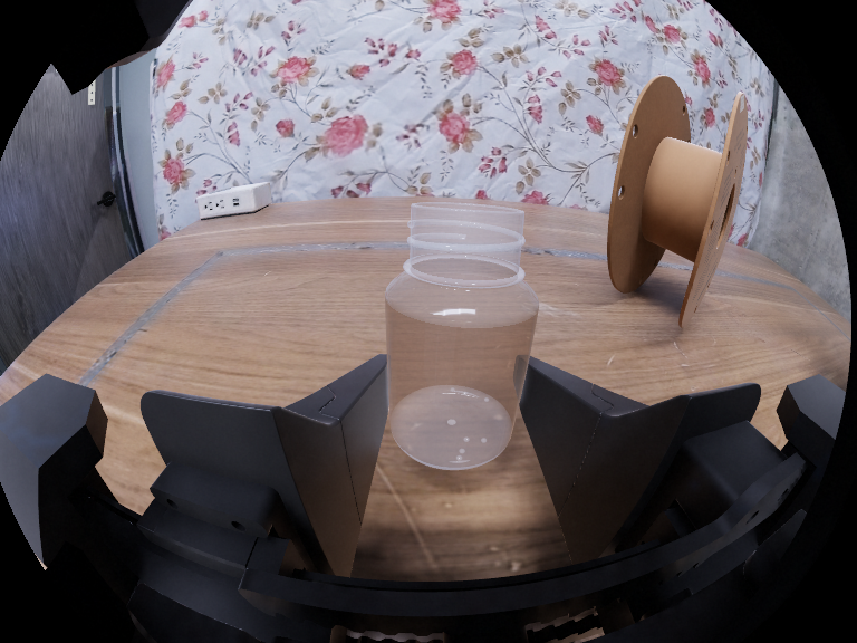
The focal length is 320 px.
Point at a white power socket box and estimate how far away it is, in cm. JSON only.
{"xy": [224, 198], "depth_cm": 45.9}
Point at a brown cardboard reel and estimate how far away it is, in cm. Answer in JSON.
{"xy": [693, 219], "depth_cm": 15.5}
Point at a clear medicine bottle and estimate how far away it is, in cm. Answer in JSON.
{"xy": [471, 289], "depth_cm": 7.4}
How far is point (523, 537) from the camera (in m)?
0.091
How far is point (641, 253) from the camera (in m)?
0.226
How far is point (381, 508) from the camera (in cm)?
10.2
